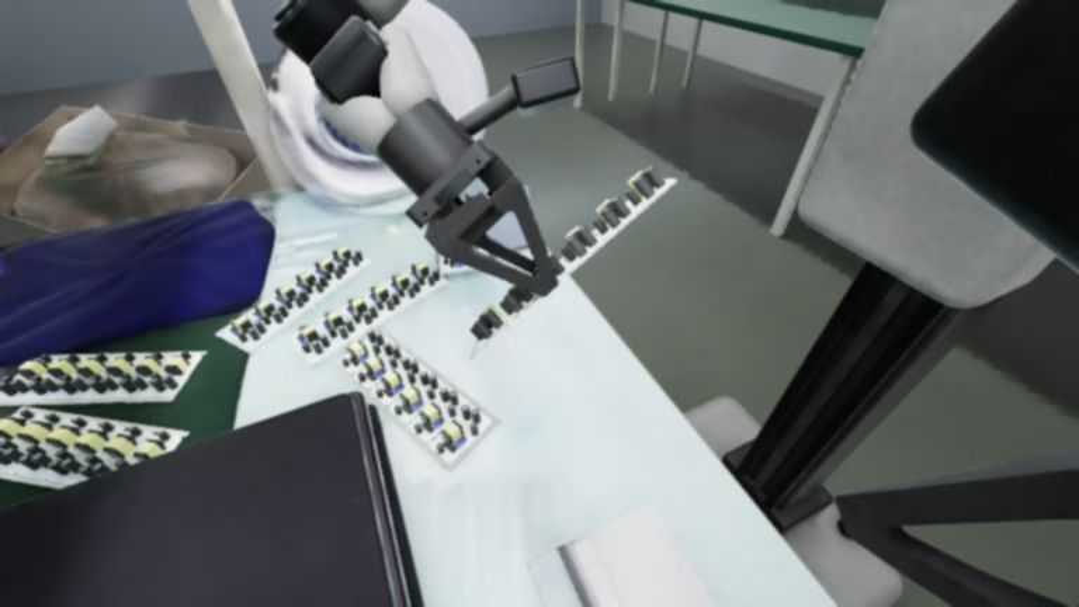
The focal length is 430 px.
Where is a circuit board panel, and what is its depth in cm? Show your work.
Location: (378, 309)
Edges: (296, 353), (434, 268)
Apparent size = sqrt((434 - 296)^2 + (353 - 268)^2) = 162 px
Actual size ≈ 18.8 cm
Depth = focal length * actual size / apparent size = 430 * 18.8 / 162 = 49.9 cm
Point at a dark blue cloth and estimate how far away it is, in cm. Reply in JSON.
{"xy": [231, 255], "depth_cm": 59.2}
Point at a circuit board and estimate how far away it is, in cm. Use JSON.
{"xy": [610, 214], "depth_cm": 29.2}
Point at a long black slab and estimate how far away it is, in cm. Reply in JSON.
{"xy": [399, 582], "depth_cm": 26.7}
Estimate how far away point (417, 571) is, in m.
0.309
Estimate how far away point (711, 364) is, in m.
1.386
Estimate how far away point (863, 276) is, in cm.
49.6
